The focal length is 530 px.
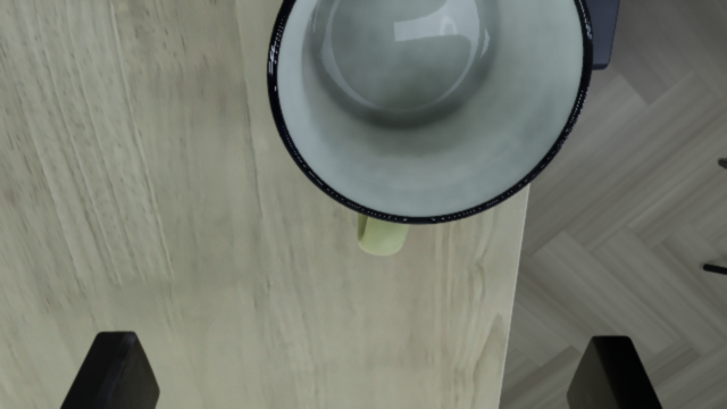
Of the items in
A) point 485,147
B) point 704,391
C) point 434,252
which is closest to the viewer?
point 485,147

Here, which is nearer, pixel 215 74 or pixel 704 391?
pixel 215 74

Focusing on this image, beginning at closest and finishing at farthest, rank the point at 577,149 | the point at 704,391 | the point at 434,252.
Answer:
the point at 434,252 < the point at 577,149 < the point at 704,391

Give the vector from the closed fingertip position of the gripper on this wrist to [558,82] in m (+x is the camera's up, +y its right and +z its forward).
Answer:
(0.061, 0.061, 0.050)

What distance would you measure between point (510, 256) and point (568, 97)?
14.3 centimetres

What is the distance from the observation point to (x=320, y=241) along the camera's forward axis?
0.282 meters

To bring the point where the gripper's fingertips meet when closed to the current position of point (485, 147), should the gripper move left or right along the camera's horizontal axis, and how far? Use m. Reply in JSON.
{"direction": "right", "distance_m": 0.045}

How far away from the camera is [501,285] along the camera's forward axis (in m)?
0.301

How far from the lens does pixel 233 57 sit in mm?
236

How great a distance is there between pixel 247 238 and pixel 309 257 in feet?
0.114

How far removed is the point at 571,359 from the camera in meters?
1.278

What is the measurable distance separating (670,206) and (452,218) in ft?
3.582

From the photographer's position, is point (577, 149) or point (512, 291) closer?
point (512, 291)

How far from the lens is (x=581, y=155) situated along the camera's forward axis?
1.027 meters

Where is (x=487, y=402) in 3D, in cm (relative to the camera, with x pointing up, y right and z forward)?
(-12.8, 8.1, 34.4)

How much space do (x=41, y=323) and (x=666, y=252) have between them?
118.8 centimetres

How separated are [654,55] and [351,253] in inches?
35.01

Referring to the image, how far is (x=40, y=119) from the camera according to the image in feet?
0.804

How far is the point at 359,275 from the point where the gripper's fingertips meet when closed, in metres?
0.178

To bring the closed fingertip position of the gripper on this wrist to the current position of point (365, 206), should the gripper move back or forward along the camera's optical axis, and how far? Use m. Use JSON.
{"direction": "forward", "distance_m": 0.059}

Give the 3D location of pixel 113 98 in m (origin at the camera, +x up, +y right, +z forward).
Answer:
(0.048, -0.114, 0.242)

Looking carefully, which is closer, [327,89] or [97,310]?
[327,89]

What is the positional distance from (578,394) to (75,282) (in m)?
0.270

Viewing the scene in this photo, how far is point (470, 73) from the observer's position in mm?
232

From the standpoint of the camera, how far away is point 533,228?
110.1cm

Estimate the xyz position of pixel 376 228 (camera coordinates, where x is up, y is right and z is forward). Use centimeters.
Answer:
(-0.9, 0.5, 19.3)

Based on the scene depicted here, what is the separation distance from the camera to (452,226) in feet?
0.922
